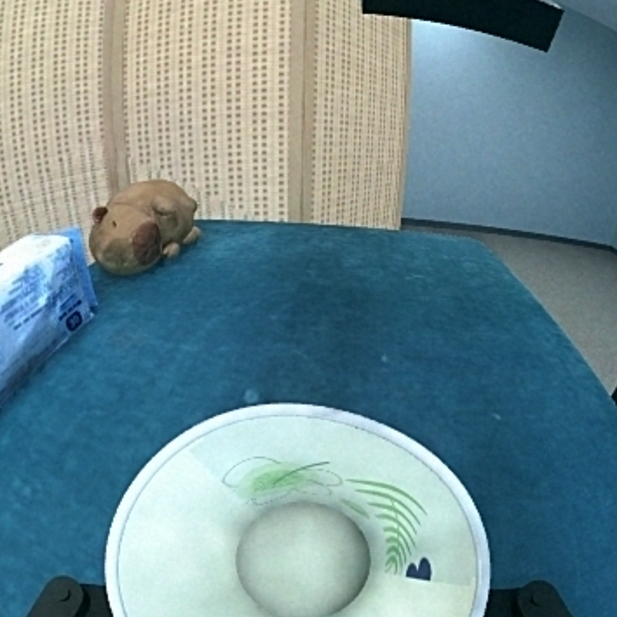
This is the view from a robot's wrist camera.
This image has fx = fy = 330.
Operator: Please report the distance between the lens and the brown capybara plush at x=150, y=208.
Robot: 16.6 inches
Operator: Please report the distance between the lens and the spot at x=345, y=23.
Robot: 24.4 inches
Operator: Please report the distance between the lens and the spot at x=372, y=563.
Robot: 3.9 inches
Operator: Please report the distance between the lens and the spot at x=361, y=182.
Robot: 35.9 inches
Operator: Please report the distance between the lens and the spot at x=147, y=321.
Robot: 13.0 inches
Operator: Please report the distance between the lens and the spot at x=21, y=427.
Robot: 7.2 inches
